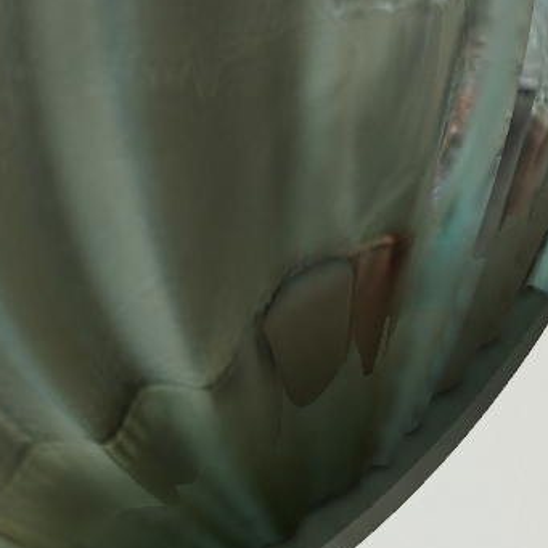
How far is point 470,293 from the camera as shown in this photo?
55.0 cm

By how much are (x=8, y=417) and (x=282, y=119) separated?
9.31 inches

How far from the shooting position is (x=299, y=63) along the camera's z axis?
0.619 ft

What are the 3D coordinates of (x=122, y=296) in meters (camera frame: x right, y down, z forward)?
(-0.076, 0.013, 0.188)

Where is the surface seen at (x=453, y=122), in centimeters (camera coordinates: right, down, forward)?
(15.4, -12.8, 29.1)

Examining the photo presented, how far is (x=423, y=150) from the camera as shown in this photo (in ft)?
0.867

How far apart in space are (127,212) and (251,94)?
0.080 m

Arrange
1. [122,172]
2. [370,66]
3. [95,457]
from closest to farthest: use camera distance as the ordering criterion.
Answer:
[122,172]
[370,66]
[95,457]

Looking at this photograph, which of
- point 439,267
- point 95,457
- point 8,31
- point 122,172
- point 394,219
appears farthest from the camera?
point 439,267

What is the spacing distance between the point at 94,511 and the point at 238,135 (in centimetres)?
32.3

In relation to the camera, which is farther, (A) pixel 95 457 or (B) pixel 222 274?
(A) pixel 95 457

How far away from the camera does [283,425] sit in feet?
1.309

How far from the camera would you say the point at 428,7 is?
0.608ft

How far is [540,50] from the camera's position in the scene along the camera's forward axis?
293mm

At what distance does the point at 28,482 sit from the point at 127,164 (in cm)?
22.7

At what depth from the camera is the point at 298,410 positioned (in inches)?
16.74

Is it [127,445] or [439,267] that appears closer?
[127,445]

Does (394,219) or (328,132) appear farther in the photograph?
(394,219)

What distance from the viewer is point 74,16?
105 millimetres

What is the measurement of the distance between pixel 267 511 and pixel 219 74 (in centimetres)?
54.5

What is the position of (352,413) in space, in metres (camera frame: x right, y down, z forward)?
(0.100, 0.194, 0.506)

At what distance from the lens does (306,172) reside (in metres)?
0.239

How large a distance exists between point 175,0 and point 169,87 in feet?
0.109
